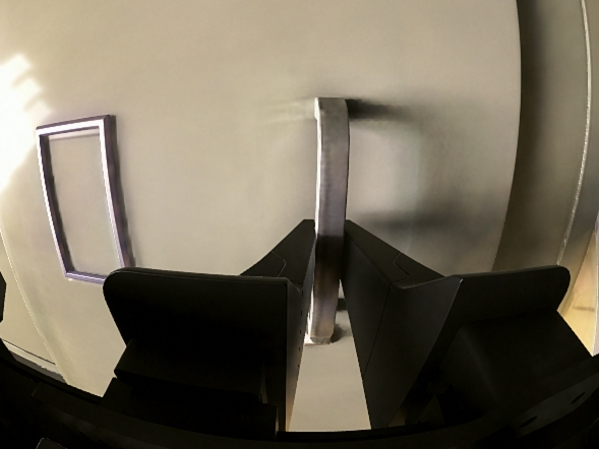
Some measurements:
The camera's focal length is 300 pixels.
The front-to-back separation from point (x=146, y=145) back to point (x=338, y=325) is 32 mm.
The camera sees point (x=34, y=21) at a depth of 81 mm.
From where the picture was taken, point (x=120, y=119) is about 104 mm away.
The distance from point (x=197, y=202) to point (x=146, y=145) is 33 mm.
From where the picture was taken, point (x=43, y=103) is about 99 mm away.
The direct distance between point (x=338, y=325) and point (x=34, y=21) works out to 227 mm.
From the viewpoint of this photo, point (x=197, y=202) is 118 mm away.
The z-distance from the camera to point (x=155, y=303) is 38 mm.
